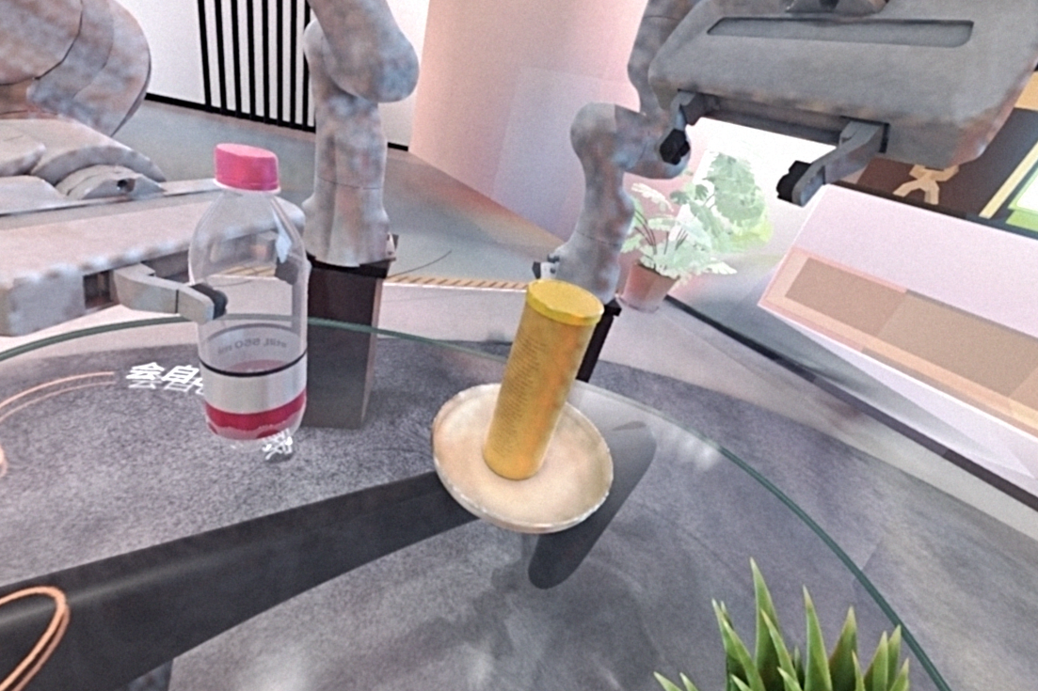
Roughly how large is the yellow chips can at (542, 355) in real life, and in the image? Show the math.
Actual size ≈ 20.9 cm
Edge pixels: (495, 473), (571, 284)
Size in the image = sqrt((571 - 495)^2 + (473 - 284)^2) = 204 px
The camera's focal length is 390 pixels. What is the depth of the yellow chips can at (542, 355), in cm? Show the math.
Distance = focal length * actual size / size in the image = 390 * 20.9 / 204 = 40.0 cm
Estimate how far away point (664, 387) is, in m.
1.441
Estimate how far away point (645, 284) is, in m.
2.036
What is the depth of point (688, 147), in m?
0.278
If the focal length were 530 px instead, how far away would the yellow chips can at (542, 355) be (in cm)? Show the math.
Distance = focal length * actual size / size in the image = 530 * 20.9 / 204 = 54.3 cm
